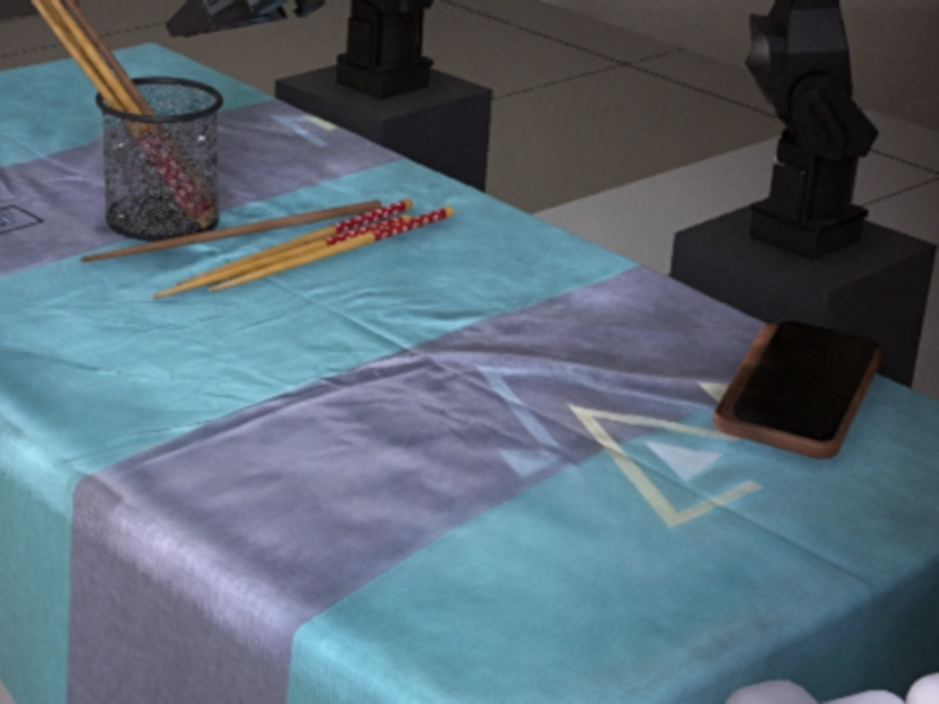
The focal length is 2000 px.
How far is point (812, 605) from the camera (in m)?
1.052
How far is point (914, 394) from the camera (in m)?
1.279
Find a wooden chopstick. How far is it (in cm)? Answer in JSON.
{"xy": [118, 88], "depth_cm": 144.1}
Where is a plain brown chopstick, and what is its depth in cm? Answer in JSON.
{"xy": [345, 210], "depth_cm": 151.3}
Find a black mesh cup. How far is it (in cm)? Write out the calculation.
Position in the image: (145, 223)
Edge pixels: (104, 159), (217, 159)
Span in pixels = 217 - 104 = 113 px
Actual span ≈ 8.2 cm
Depth = focal length × actual span / span in pixels = 2000 × 8.2 / 113 = 145.1 cm
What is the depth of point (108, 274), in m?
1.408
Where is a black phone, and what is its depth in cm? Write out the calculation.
Position in the image: (799, 396)
Edge pixels: (737, 369), (862, 404)
Span in pixels = √((862 - 737)² + (404 - 369)²) = 130 px
Actual span ≈ 8.0 cm
Depth = focal length × actual span / span in pixels = 2000 × 8.0 / 130 = 123.1 cm
